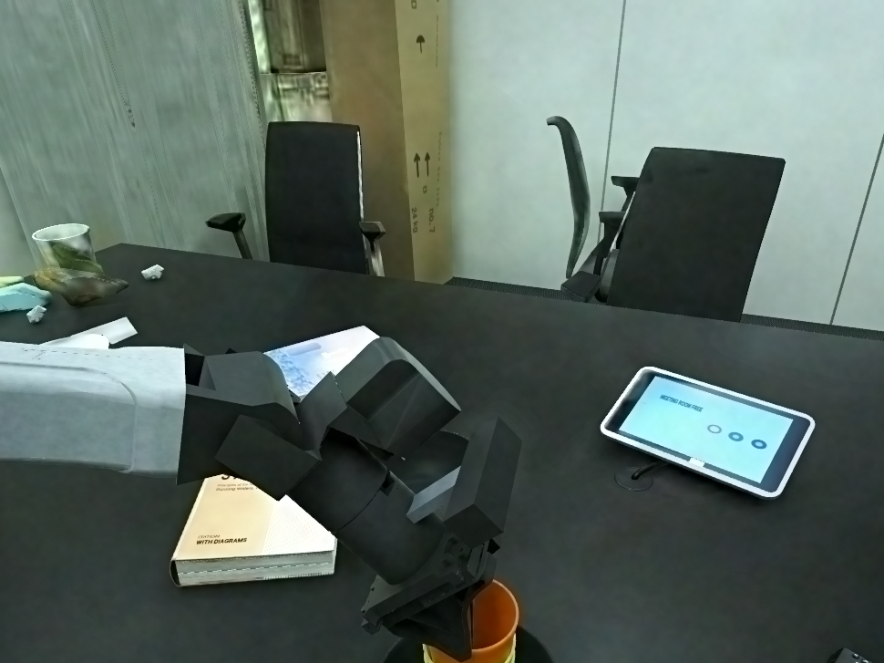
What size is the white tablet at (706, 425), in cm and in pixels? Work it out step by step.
Actual size ~ 26.6 cm
Endpoints: (622, 393), (797, 461)
Size in pixels = sqrt((797 - 622)**2 + (461 - 393)**2) = 188 px
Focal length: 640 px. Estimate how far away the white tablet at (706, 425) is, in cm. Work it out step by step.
Depth = focal length * actual size / size in pixels = 640 * 26.6 / 188 = 90.6 cm
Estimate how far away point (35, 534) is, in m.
0.849
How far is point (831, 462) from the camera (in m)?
0.957
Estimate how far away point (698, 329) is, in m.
1.371
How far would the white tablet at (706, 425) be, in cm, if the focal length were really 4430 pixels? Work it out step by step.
Depth = focal length * actual size / size in pixels = 4430 * 26.6 / 188 = 626.8 cm
